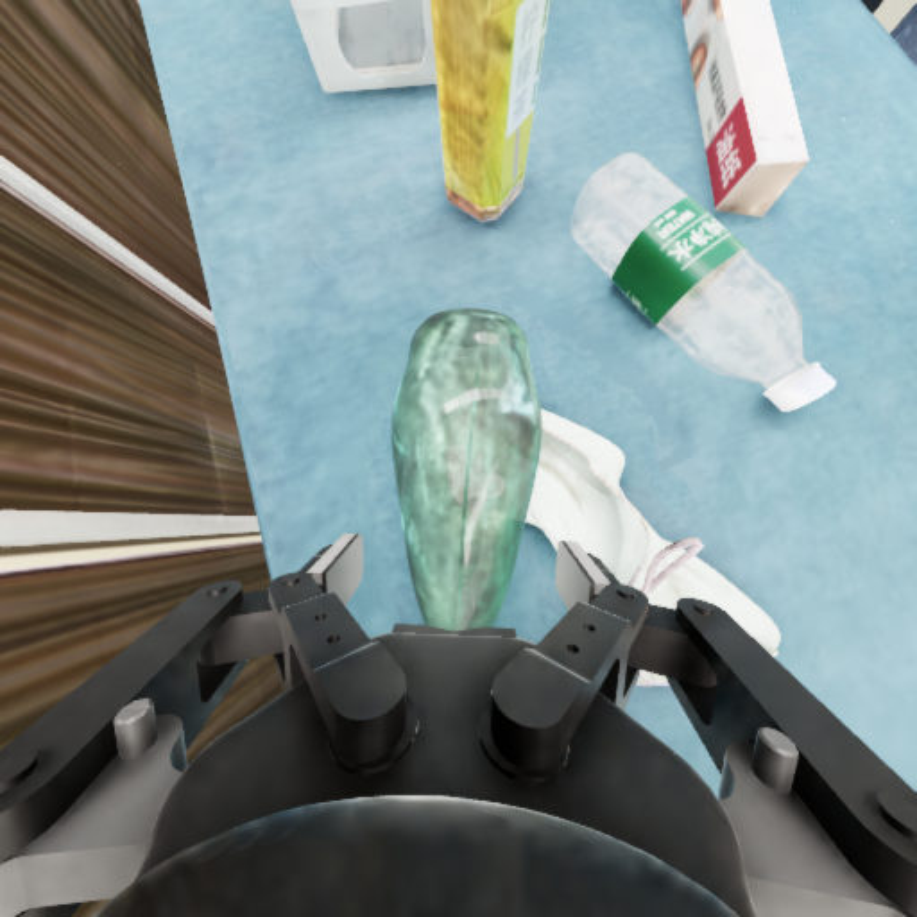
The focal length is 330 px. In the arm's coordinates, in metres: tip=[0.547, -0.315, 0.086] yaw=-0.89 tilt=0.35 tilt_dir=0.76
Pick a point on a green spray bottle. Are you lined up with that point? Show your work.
Green spray bottle: at (473, 504)
Where the gripper would land: (461, 547)
Offset right in the image ≈ 0.005 m
Offset up in the image ≈ 0.023 m
Image right, in the arm's axes = (cos(yaw), sin(yaw)) = (cos(-0.89), sin(-0.89)) = (0.629, -0.777)
Image up, in the arm's axes = (-sin(yaw), cos(yaw)) = (0.777, 0.629)
Move = offset right · image right + offset up · image up = 0.005 · (0.629, -0.777) + 0.023 · (0.777, 0.629) = (0.021, 0.011) m
Goal = tip + move = (0.547, -0.315) + (0.021, 0.011) = (0.568, -0.304) m
Length of the move = √(0.021² + 0.011²) = 0.024 m
Lined up (within 0.02 m)? 0.024 ≥ 0.02, so no
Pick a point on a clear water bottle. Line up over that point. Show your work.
Clear water bottle: at (699, 264)
Where the gripper would land: (461, 547)
Offset right in the image ≈ 0.156 m
Offset up in the image ≈ 0.193 m
Image right, in the arm's axes = (cos(yaw), sin(yaw)) = (cos(-0.89), sin(-0.89)) = (0.629, -0.777)
Image up, in the arm's axes = (-sin(yaw), cos(yaw)) = (0.777, 0.629)
Move = offset right · image right + offset up · image up = 0.156 · (0.629, -0.777) + 0.193 · (0.777, 0.629) = (0.248, 0.000) m
Goal = tip + move = (0.547, -0.315) + (0.248, 0.000) = (0.795, -0.315) m
Length of the move = √(0.248² + 0.000²) = 0.248 m
Lined up already (within 0.02 m)? 0.248 ≥ 0.02, so no
